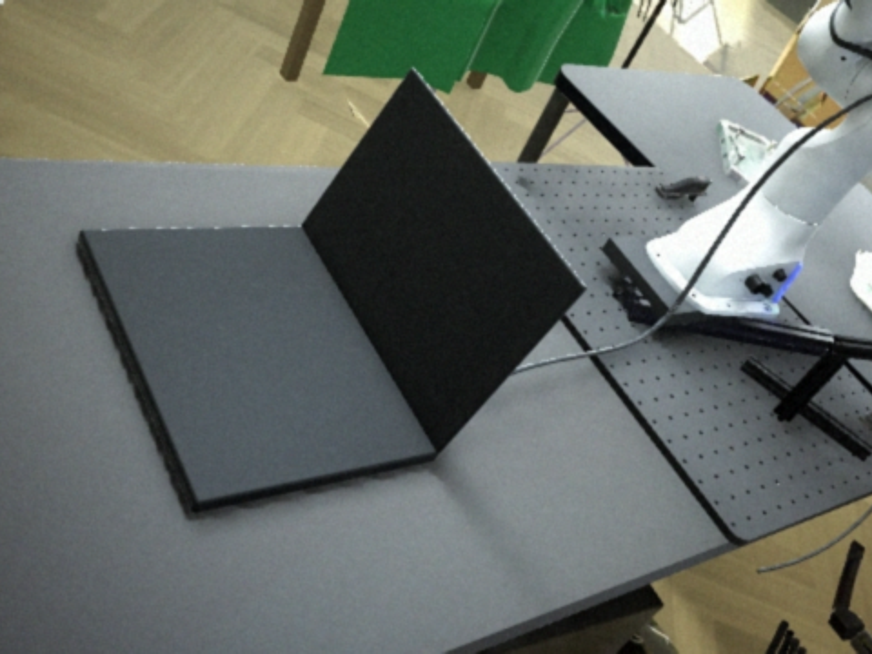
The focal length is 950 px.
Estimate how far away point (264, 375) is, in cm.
90.4
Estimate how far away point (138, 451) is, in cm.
80.4
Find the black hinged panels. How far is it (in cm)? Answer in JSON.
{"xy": [366, 326], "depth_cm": 100.9}
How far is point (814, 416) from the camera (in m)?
1.277
